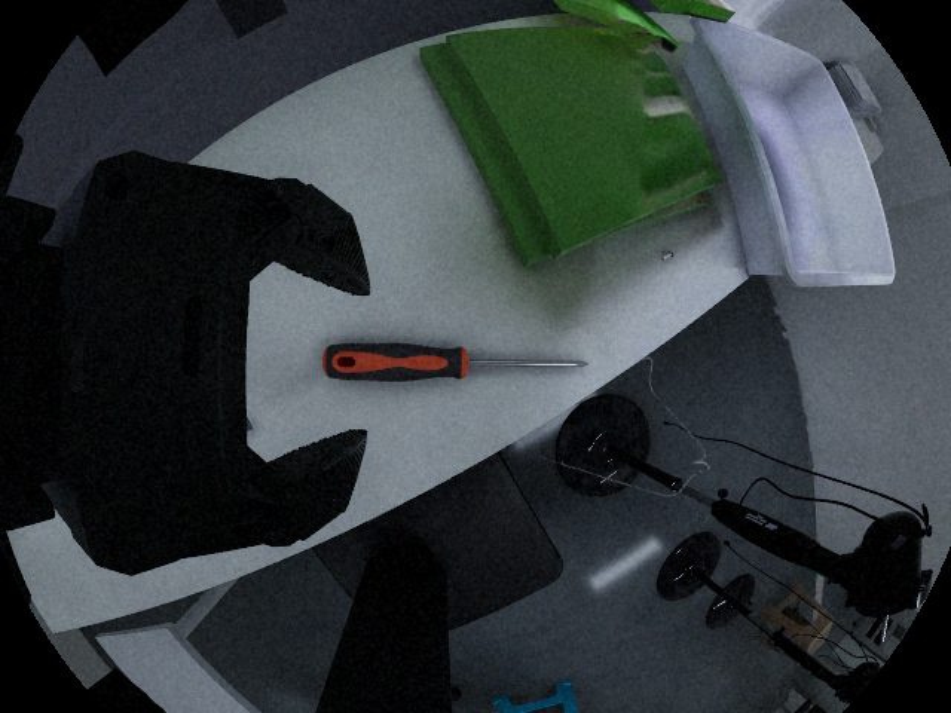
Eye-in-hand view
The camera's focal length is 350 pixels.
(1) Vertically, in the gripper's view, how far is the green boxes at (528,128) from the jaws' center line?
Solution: Target offset 17.6 centimetres up.
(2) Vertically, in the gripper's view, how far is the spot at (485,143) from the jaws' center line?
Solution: Target offset 17.4 centimetres up.
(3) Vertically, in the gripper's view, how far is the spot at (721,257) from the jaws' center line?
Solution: Target offset 10.4 centimetres up.
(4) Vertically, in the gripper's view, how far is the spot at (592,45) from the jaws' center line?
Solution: Target offset 30.4 centimetres up.
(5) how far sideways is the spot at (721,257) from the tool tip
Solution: Approximately 29.6 centimetres right.
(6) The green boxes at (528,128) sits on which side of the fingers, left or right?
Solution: From what I can see, right.
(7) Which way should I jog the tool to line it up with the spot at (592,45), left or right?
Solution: Confirmed: right.
